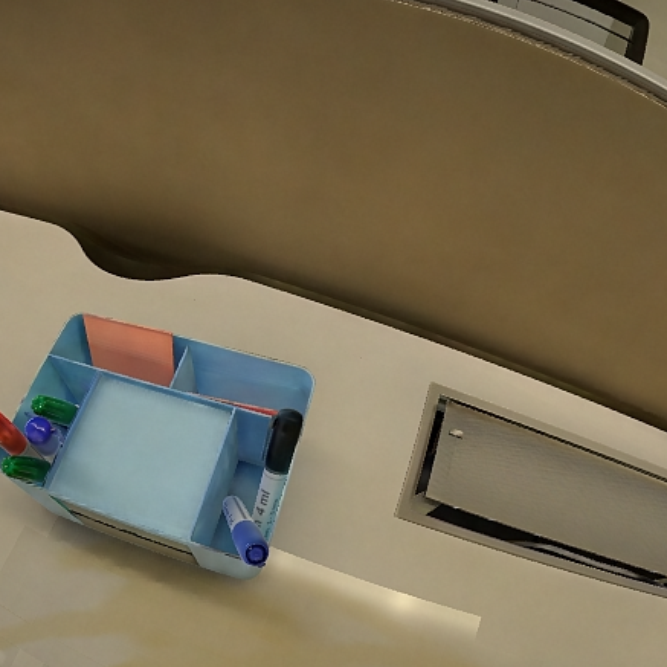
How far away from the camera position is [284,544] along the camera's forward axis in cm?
37.1

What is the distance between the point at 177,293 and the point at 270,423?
246mm

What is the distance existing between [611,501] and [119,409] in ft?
1.499

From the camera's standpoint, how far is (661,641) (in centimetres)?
35.3

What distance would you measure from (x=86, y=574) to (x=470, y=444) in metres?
0.352

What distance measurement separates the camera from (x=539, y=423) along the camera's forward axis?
1.542 feet

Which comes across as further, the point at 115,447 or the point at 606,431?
the point at 606,431

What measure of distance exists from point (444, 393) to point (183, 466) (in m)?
0.267

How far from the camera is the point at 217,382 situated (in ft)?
1.293

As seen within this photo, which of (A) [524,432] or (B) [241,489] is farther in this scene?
(A) [524,432]

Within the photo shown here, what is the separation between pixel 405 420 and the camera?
452 millimetres

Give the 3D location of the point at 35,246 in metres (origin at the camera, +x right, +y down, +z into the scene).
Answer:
(-0.349, -0.110, 0.514)

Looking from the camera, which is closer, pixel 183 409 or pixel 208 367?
pixel 183 409

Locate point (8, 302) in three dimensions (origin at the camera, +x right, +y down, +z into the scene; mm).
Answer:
(-351, -39, 463)

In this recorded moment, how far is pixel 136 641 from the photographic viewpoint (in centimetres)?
30.5

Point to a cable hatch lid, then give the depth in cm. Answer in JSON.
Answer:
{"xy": [582, 513], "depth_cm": 41.9}

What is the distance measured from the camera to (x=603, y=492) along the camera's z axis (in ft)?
1.428

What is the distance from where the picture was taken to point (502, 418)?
1.546 ft
